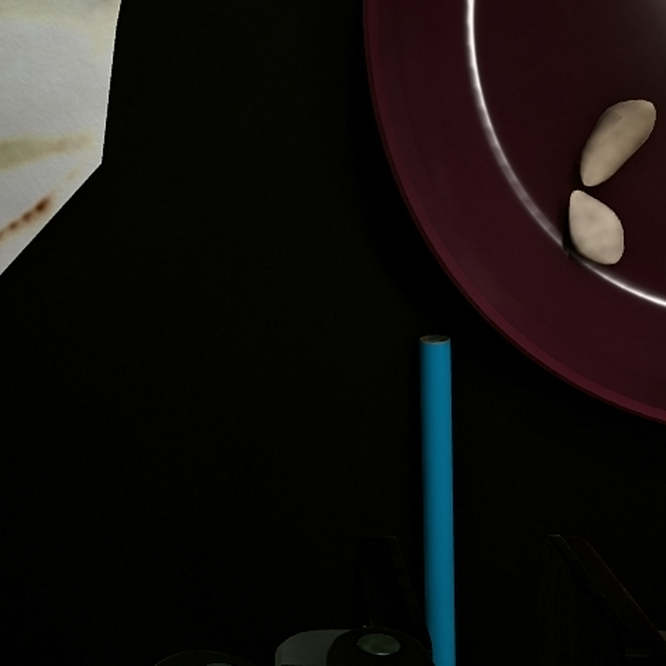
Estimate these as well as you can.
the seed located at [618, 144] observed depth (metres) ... 0.228
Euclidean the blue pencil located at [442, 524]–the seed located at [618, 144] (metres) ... 0.096
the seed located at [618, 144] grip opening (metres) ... 0.010
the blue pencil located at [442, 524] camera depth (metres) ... 0.251
